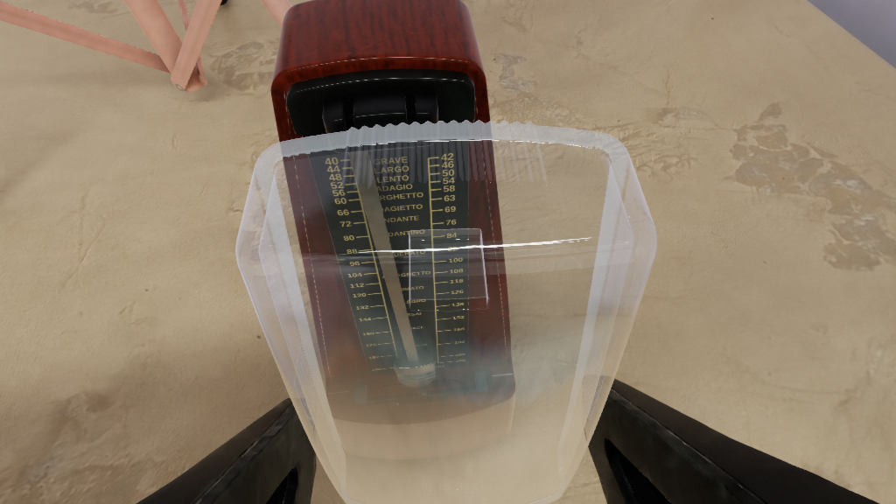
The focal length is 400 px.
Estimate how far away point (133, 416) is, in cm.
22.1
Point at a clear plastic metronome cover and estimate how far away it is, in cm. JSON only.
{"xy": [469, 380], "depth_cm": 4.6}
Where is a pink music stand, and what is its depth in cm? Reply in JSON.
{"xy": [170, 47], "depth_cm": 28.8}
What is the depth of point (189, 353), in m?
0.239
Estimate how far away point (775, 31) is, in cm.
42.5
